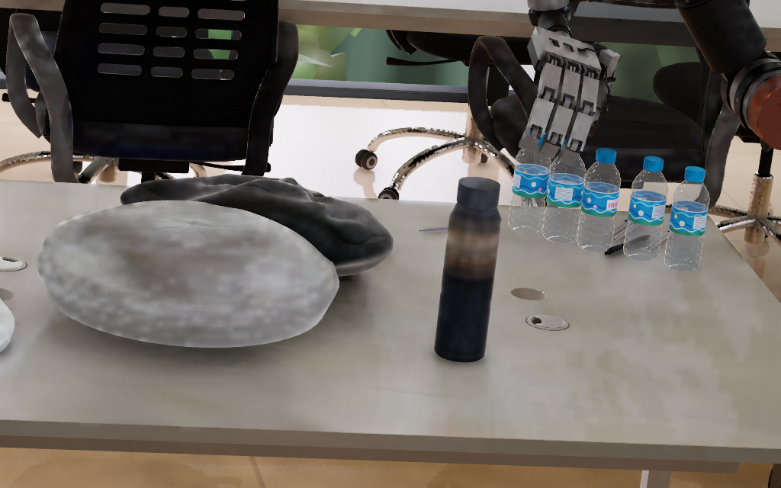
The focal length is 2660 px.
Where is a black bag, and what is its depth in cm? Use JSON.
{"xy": [371, 244], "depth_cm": 376.6}
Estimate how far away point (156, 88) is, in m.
5.481
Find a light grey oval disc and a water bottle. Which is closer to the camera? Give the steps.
Light grey oval disc: pixel (258, 261), depth ≈ 361.9 cm
Water bottle: pixel (681, 249), depth ≈ 416.4 cm
Compare the depths: 361.9 < 416.4
Closer: light grey oval disc
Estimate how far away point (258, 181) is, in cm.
389.3
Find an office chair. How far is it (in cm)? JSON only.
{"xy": [205, 56], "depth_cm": 548.0}
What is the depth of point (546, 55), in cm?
414.9
